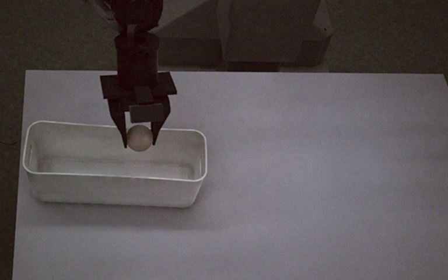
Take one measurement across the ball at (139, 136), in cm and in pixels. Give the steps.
Real size ~ 3.9 cm
Opposite edges: (139, 124), (139, 151)
Size in the image = 151 - 124 = 27 px
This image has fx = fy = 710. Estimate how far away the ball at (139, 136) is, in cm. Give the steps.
Depth = focal length * real size / size in the image = 710 * 3.9 / 27 = 102.6 cm
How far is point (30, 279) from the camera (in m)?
1.043
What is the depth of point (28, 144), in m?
1.078
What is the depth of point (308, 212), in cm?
117.9
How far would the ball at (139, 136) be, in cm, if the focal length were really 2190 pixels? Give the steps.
Depth = focal length * real size / size in the image = 2190 * 3.9 / 27 = 316.3 cm
